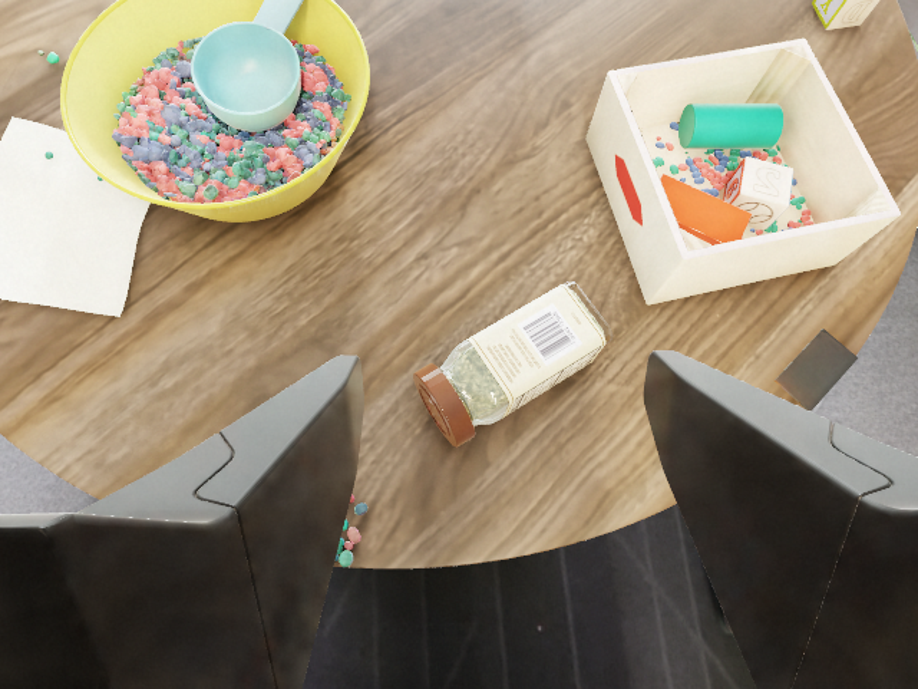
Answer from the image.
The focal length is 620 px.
gripper has to go right for the green block seen at <753, 125>? Reply YES or NO.

YES

In the direction the fingers point, how far is the block seen at <773, 188> ahead of the jaws? Roughly is fine.

Close to 11 in.

How far in the gripper's pointing direction does the jar seen at <542, 330> lie beyond the fingertips? Roughly is fine.

Something like 8 in.

How close are the fingertips to the wooden box seen at <661, 98>, distance-wise? Roughly is fine.

I'd put it at 14 in.

Describe the move, relative to the hand, that would put the fingertips at the teal measuring scoop. Roughly is fine.

6 in to the left, 1 in up and 13 in forward, gripper frame.

